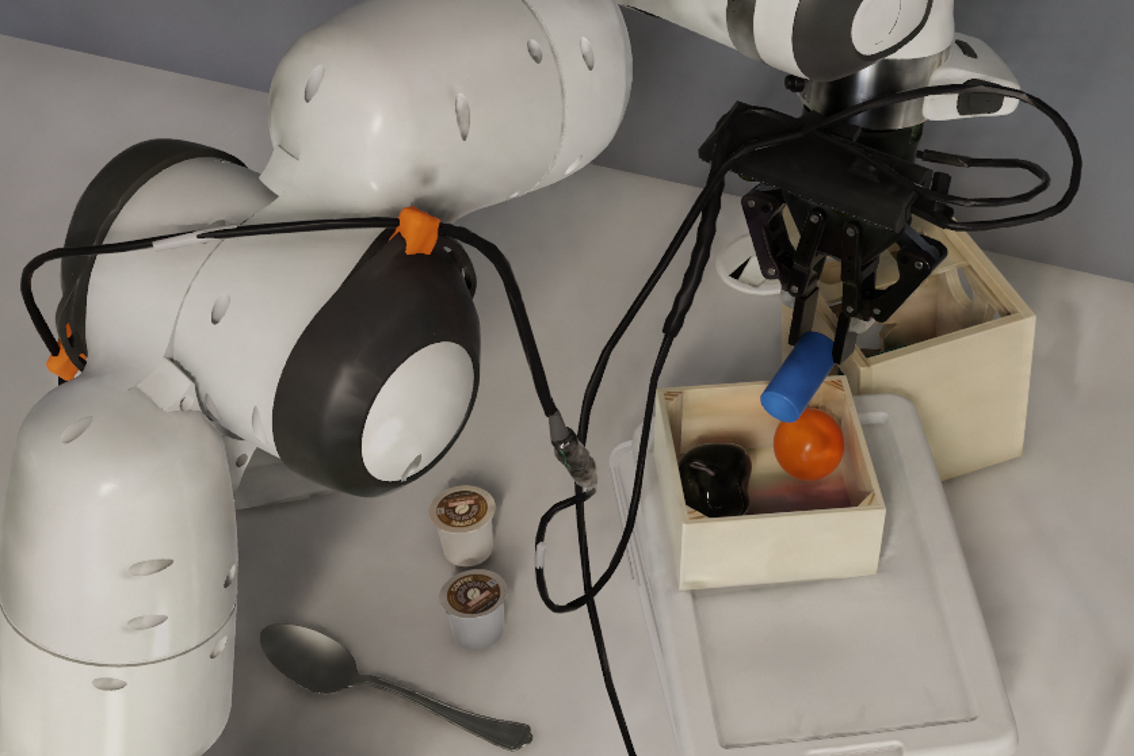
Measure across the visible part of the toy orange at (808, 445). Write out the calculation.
Real size ≈ 4.9 cm
Edges: (777, 463), (841, 428)
Size in the image = sqrt((841 - 777)^2 + (463 - 428)^2) = 73 px
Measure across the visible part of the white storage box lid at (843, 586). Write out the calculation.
Real size ≈ 20.5 cm
Edges: (657, 615), (967, 567)
Size in the image = sqrt((967 - 657)^2 + (615 - 567)^2) = 314 px
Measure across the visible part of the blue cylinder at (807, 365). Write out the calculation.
Real size ≈ 6.4 cm
Edges: (772, 417), (827, 336)
Size in the image = sqrt((827 - 772)^2 + (417 - 336)^2) = 98 px
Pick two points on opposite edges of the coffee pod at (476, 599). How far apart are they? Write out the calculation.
Real size ≈ 5.7 cm
Edges: (464, 571), (494, 643)
Size in the image = sqrt((494 - 464)^2 + (643 - 571)^2) = 78 px
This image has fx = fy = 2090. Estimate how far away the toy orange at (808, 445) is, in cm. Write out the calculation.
Depth = focal length * real size / size in the image = 2090 * 4.9 / 73 = 140.3 cm
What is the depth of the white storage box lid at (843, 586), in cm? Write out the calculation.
Depth = focal length * real size / size in the image = 2090 * 20.5 / 314 = 136.4 cm
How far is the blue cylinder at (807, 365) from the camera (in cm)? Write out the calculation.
Depth = focal length * real size / size in the image = 2090 * 6.4 / 98 = 136.5 cm
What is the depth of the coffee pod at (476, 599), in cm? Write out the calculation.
Depth = focal length * real size / size in the image = 2090 * 5.7 / 78 = 152.7 cm
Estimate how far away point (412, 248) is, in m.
0.896
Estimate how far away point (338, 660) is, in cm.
152.7
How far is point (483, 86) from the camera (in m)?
0.924
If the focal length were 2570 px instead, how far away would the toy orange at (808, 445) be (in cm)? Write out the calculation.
Depth = focal length * real size / size in the image = 2570 * 4.9 / 73 = 172.5 cm
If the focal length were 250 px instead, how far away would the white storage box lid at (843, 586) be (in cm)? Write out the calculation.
Depth = focal length * real size / size in the image = 250 * 20.5 / 314 = 16.3 cm
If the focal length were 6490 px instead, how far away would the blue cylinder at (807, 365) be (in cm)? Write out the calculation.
Depth = focal length * real size / size in the image = 6490 * 6.4 / 98 = 423.8 cm
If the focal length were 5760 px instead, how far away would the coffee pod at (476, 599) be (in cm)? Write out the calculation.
Depth = focal length * real size / size in the image = 5760 * 5.7 / 78 = 420.9 cm
